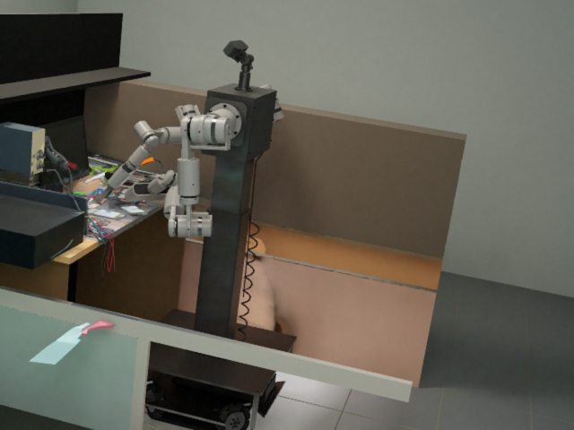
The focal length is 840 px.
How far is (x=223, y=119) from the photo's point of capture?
2.697 m

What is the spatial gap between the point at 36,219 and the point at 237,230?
0.761 meters

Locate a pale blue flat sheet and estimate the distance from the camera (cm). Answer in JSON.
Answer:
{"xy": [54, 353], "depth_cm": 241.0}

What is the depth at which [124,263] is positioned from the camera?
13.152 feet

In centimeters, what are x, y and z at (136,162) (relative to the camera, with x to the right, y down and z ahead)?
(-59.4, -20.7, 330.4)

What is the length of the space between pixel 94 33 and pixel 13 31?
0.674 meters

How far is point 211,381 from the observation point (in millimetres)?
3087

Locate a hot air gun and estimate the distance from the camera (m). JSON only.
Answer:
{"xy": [56, 156], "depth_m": 3.036}

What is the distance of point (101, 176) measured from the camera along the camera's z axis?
11.563 feet

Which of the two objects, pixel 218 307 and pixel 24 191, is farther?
pixel 218 307

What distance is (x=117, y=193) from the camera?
351.1 centimetres

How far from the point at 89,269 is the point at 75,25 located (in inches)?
46.14

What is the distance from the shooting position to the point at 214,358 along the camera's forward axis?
3267mm

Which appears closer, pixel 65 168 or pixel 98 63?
pixel 65 168

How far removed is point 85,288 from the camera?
409.4cm

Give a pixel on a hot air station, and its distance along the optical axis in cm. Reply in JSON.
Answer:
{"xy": [21, 141], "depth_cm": 293.4}

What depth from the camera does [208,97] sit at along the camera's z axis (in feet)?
9.722

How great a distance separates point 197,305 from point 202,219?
0.573 metres

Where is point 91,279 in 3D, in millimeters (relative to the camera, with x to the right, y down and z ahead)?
(-955, 317, 4074)

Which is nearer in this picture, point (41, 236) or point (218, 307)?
point (41, 236)
